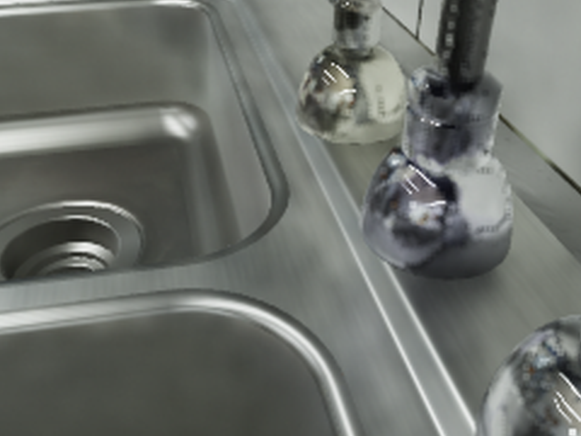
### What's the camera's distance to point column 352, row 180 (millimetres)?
The depth is 297 mm.

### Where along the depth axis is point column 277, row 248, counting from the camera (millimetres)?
I'd say 268 mm.

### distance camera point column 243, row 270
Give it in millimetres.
Close to 257 mm.

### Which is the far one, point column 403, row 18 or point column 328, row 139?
Point column 403, row 18 sits farther back.

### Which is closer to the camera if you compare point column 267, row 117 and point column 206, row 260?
The closer one is point column 206, row 260.

